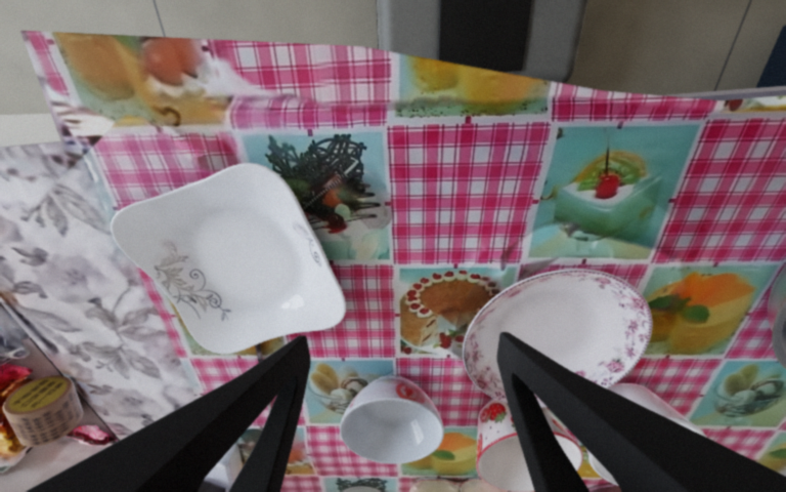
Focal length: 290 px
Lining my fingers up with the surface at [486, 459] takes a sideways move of 108 mm to the right.
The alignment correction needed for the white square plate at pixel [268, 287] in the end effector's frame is 133 mm to the left and 74 mm down.
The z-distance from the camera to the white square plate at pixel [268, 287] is 295 mm.
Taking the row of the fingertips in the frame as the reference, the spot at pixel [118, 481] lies below it.
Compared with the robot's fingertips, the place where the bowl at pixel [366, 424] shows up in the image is lower.
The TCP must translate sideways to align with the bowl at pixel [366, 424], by 39 mm to the left.
